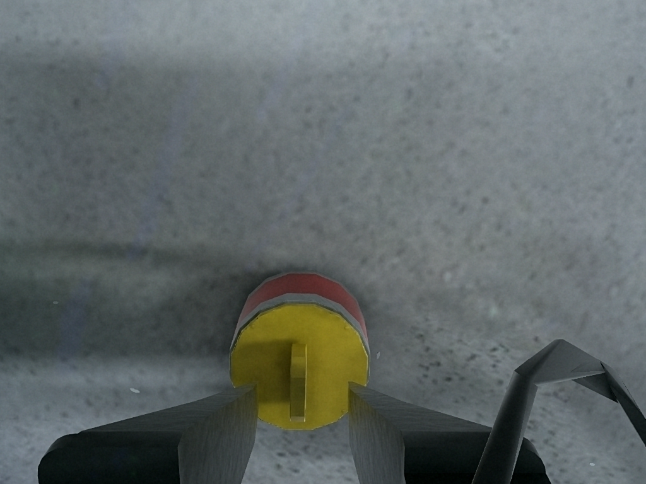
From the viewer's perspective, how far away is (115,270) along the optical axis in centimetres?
26.7

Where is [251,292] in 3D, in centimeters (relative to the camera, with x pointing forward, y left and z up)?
(27.0, 2.9, -2.0)

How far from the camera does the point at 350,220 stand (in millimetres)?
262

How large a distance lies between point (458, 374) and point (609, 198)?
0.301 ft

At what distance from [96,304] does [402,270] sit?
0.123 m

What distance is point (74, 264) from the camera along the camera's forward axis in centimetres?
26.6

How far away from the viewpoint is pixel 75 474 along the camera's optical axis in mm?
138

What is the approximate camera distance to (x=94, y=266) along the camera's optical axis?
10.49 inches

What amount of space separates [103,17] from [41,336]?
128 millimetres

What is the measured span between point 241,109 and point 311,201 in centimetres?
4.3

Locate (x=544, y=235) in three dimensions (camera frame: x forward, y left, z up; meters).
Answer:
(0.264, -0.086, 0.003)

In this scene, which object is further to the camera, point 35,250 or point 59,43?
point 35,250

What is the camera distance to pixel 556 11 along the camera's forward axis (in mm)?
241

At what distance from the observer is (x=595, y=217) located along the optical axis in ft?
0.860

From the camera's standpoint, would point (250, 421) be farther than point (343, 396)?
No

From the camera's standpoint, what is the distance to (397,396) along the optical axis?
28.3 centimetres

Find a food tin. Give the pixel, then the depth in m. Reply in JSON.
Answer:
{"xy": [335, 293], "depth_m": 0.251}

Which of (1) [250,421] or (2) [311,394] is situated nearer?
(1) [250,421]
